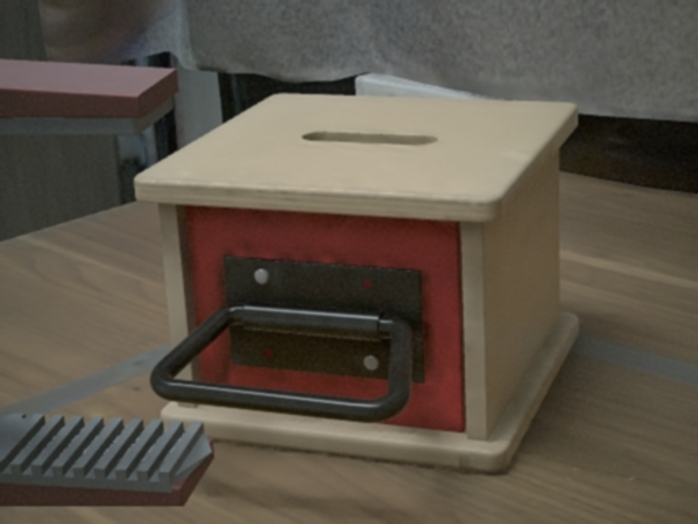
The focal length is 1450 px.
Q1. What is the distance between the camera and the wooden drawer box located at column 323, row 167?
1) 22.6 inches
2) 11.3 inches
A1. 1) 22.6 inches

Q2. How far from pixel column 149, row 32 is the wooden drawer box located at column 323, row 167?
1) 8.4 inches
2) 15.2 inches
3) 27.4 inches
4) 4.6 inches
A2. 3) 27.4 inches

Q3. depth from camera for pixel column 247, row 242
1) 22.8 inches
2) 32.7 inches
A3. 1) 22.8 inches

